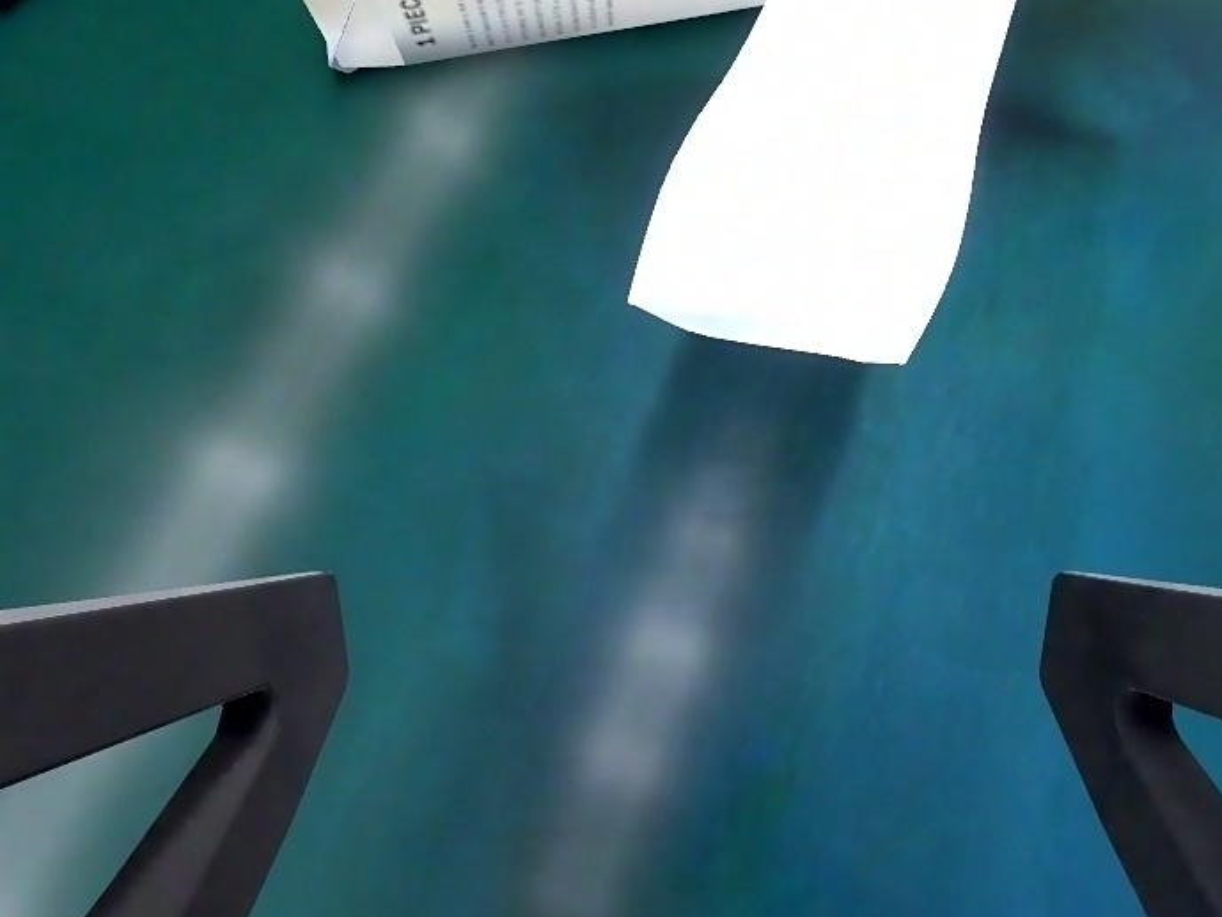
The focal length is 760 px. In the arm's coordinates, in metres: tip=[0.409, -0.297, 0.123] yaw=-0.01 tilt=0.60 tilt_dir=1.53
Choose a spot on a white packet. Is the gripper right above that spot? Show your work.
White packet: at (818, 192)
Going straight down, the gripper lands at: (676, 664)
Gap right in the picture ≈ 0.023 m
Gap up in the picture ≈ 0.076 m
Picture right, in the arm's axes = (cos(yaw), sin(yaw)) = (cos(-0.01), sin(-0.01)) = (1.000, -0.010)
Picture up, in the arm's axes = (-sin(yaw), cos(yaw)) = (0.010, 1.000)
Move = gap right · picture right + gap up · picture up = 0.023 · (1.000, -0.010) + 0.076 · (0.010, 1.000) = (0.024, 0.076) m
New position = tip + move = (0.409, -0.297) + (0.024, 0.076) = (0.433, -0.221) m
Distance to move = √(0.024² + 0.076²) = 0.080 m
Lined up (within 0.02 m)? 0.080 ≥ 0.02, so no
